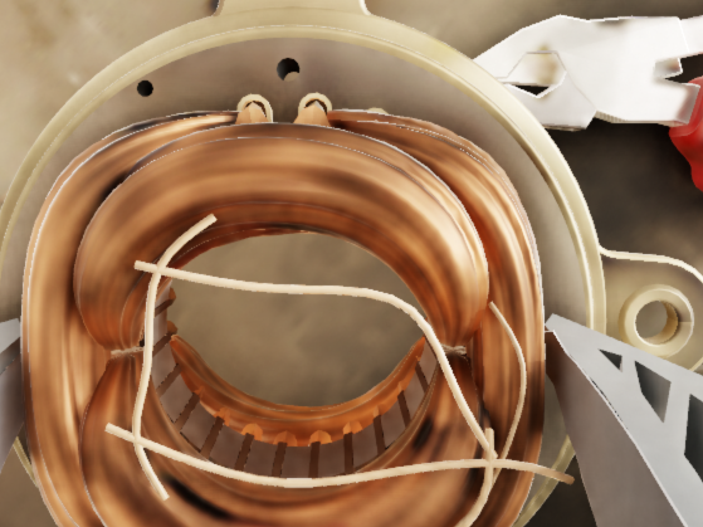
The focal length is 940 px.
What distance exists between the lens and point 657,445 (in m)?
0.102

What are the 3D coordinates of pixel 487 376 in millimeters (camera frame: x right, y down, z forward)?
(18, 15, 125)

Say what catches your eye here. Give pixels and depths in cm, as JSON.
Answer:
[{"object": "copper wound stator", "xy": [164, 499], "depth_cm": 11.8}]

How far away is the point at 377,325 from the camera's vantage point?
0.220 m

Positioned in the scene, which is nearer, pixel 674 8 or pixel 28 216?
pixel 28 216

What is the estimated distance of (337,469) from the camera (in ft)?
0.487

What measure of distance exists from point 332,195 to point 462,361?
32mm

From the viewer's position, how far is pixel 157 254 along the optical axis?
117 mm

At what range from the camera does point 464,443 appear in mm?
120

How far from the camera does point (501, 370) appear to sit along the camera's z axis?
0.124m

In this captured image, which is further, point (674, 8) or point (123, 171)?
point (674, 8)

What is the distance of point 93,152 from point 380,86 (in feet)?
0.142

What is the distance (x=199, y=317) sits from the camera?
219 millimetres

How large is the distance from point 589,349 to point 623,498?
28 millimetres

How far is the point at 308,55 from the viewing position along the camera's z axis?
0.140 m

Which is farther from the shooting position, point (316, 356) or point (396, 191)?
point (316, 356)

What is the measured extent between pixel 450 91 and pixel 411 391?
5.1 cm

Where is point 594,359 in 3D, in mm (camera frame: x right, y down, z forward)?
(32, 13, 125)
